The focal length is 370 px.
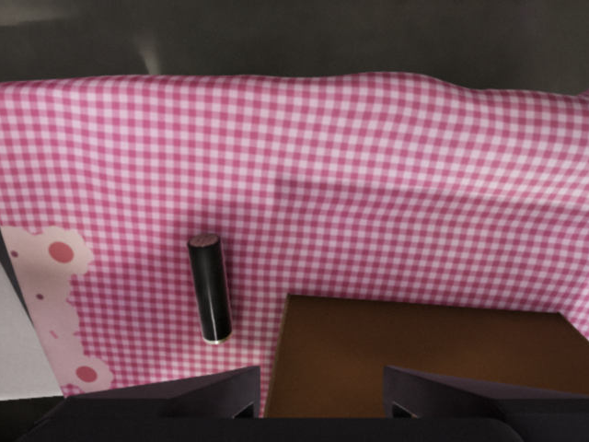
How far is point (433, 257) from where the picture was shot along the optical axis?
24.2cm

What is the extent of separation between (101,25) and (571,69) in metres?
0.75

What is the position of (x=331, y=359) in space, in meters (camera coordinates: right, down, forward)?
(0.021, 0.077, 0.203)

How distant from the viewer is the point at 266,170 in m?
0.22

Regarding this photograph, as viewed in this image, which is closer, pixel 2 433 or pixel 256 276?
pixel 256 276

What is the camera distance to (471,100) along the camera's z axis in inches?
7.99

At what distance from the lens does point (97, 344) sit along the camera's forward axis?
28.4 cm

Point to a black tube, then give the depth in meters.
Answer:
(210,328), 0.246 meters

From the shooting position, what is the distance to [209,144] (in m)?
0.22

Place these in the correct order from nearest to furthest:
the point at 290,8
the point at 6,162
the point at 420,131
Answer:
1. the point at 420,131
2. the point at 6,162
3. the point at 290,8

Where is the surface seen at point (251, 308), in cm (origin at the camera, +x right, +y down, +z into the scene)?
(-3.0, 6.2, 26.4)

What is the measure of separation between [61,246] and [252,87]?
0.17 metres

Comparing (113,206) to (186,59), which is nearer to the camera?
(113,206)

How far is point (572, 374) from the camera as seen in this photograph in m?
0.20

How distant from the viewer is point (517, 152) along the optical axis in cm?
20.4

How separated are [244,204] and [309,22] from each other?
0.45 metres

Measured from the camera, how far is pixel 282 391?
0.18 metres

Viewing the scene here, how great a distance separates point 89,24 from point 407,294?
0.63 metres
